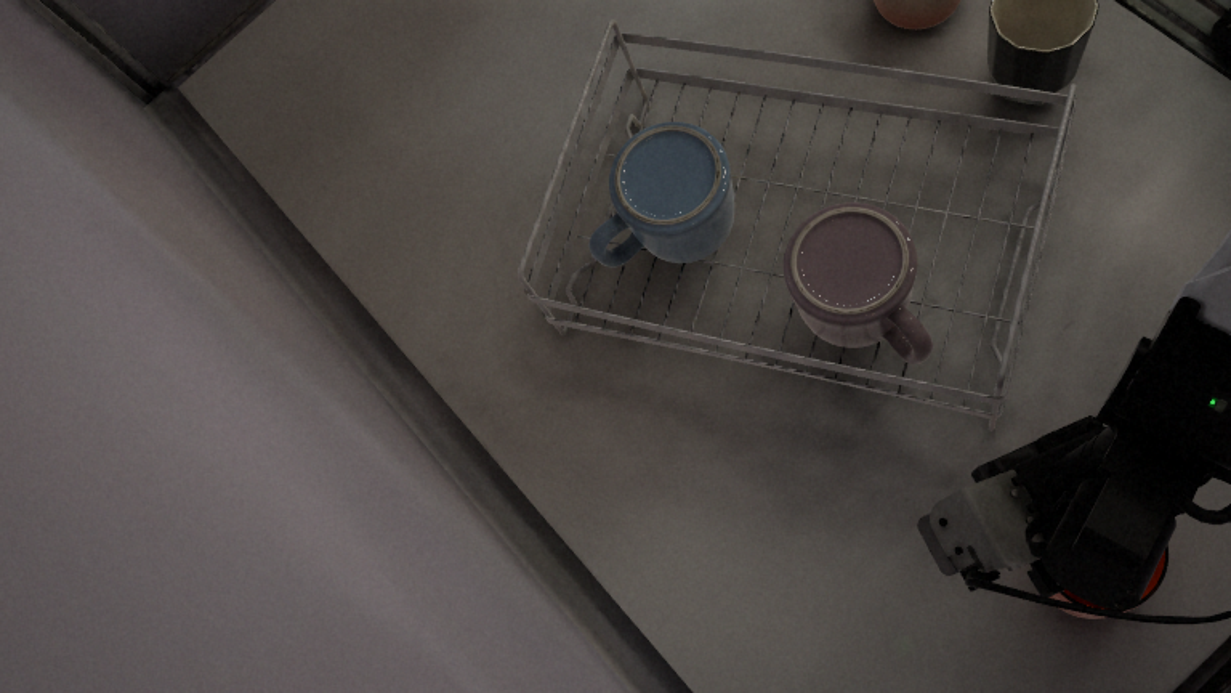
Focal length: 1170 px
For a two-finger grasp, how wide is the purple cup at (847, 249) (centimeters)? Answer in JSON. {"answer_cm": 9.6}
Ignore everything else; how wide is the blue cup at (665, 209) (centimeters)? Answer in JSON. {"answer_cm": 10.2}
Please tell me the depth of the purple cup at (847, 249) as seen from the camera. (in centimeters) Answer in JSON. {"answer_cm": 93.1}
